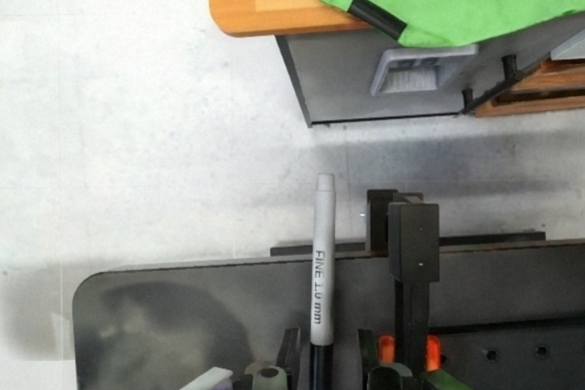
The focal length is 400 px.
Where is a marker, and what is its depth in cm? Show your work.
Position in the image: (323, 261)
Opposite edges: (322, 345), (325, 172)
Size in the image = sqrt((325 - 322)^2 + (345 - 172)^2) = 173 px
Physical size ≈ 8.8 cm
Depth = focal length * physical size / size in the image = 400 * 8.8 / 173 = 20.3 cm
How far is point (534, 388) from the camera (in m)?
0.201
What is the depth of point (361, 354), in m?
0.162
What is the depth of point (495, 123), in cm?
92.1
